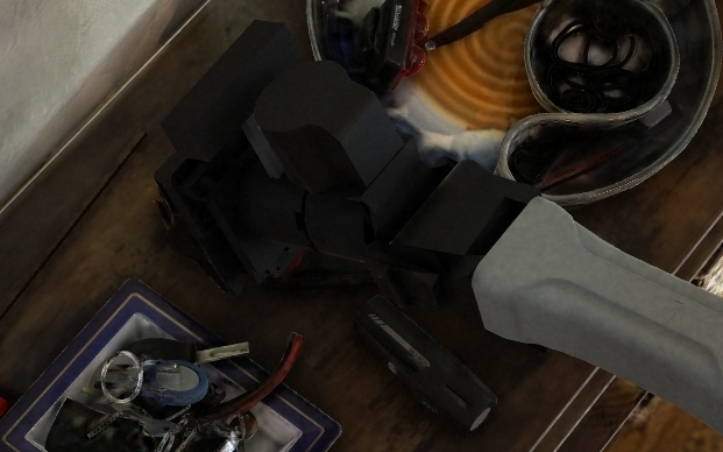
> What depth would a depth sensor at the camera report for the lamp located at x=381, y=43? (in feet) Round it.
5ft.
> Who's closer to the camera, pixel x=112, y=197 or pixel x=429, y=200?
Pixel x=429, y=200.
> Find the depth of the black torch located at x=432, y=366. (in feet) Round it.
5ft.
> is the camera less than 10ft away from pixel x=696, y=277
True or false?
True.
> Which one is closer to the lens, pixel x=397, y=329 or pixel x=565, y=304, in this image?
Pixel x=565, y=304.
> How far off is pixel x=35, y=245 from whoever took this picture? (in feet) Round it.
5ft.
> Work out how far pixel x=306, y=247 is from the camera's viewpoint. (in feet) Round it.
4ft.
